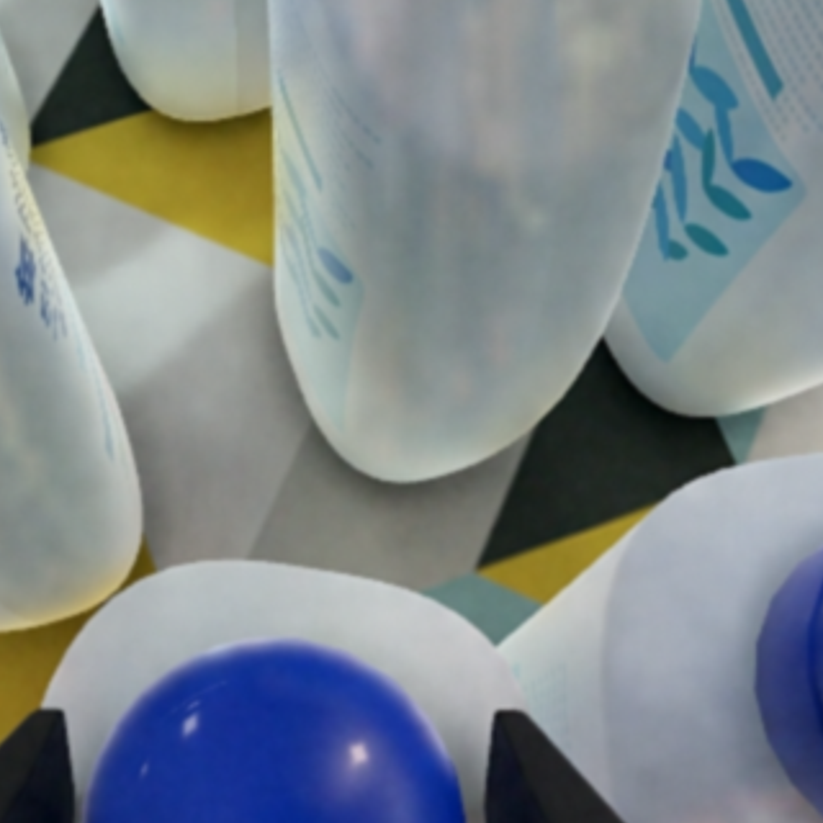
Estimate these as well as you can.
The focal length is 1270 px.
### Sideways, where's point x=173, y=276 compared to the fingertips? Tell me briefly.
Looks like 34 millimeters left.

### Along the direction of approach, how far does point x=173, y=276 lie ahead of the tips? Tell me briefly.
Around 246 millimeters to go.

